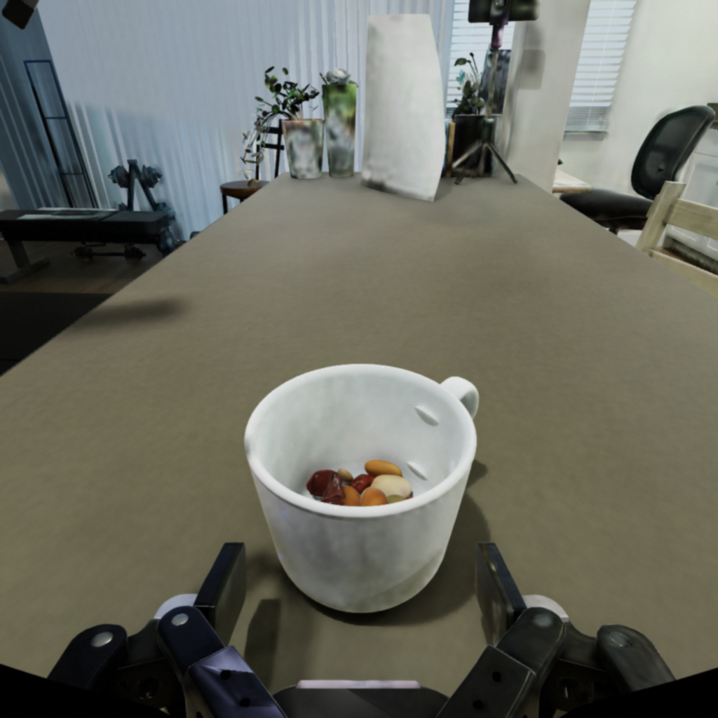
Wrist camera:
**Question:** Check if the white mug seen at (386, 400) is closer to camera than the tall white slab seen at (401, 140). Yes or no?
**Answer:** yes

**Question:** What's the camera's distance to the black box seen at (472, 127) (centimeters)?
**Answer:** Roughly 108.9cm from the viewpoint.

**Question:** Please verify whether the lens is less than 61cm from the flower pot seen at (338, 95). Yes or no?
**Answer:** no

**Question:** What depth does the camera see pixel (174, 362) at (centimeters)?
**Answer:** About 36.4cm from the camera.

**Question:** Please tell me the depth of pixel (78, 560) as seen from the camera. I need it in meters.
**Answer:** Looks like 0.209m.

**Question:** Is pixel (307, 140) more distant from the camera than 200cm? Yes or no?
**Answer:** no

